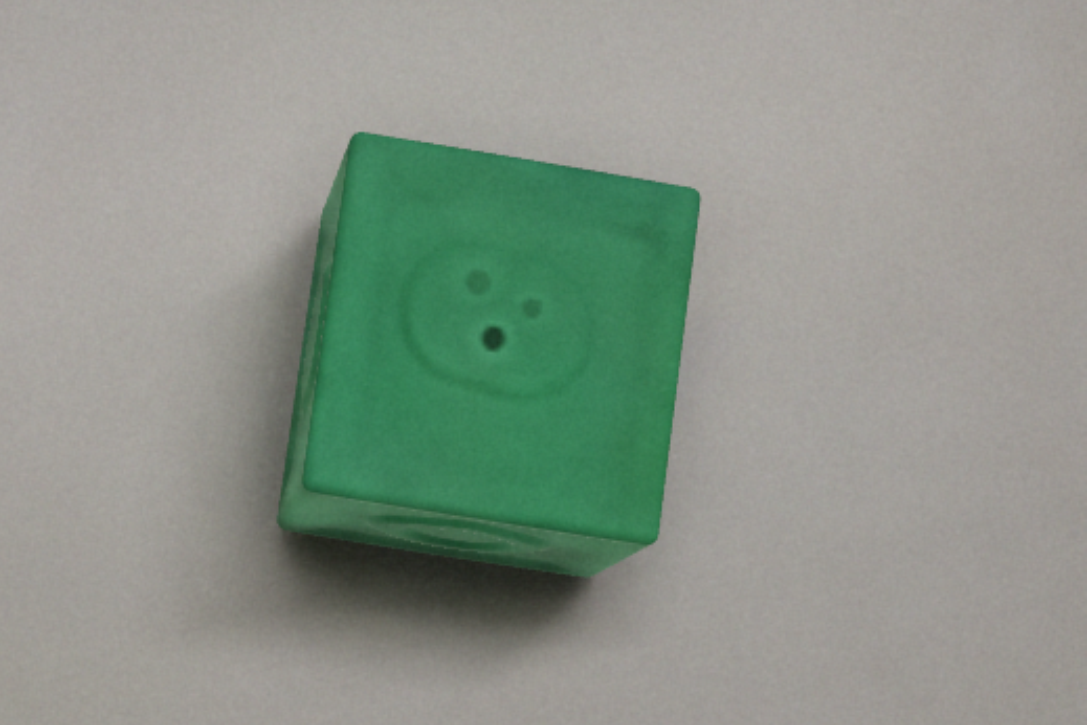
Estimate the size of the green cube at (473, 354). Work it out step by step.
Actual size ~ 5.9 cm
Edge pixels: (303, 329), (676, 384)
Size in pixels = sqrt((676 - 303)**2 + (384 - 329)**2) = 377 px
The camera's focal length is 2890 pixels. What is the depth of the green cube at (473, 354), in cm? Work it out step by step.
Distance = focal length * actual size / size in pixels = 2890 * 5.9 / 377 = 45.2 cm
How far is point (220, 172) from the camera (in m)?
0.483
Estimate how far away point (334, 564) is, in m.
0.474
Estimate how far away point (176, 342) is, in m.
0.477
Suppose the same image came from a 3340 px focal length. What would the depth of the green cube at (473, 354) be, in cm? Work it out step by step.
Distance = focal length * actual size / size in pixels = 3340 * 5.9 / 377 = 52.3 cm
